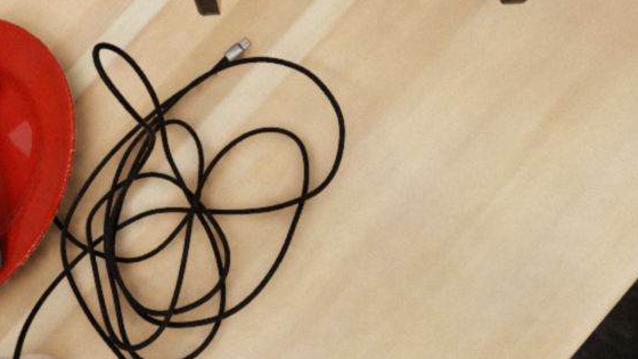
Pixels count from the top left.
Measured from the camera, the point at (x=199, y=218) is 349 millimeters away.
From the black cable at (x=108, y=253) to the point at (x=160, y=279) it is 42 millimeters.
Given the point at (x=471, y=308) and the point at (x=111, y=27), the farther one from the lens is the point at (x=111, y=27).
From where the picture was taken, the point at (x=173, y=102) is about 368 millimeters away.
Measured point to point, the point at (x=530, y=166) and the point at (x=199, y=266) are 240 millimeters apart.
The photo places the point at (x=199, y=266) at a depth of 358 millimeters.
From the lens, the black cable at (x=108, y=253) is about 349 millimeters away.
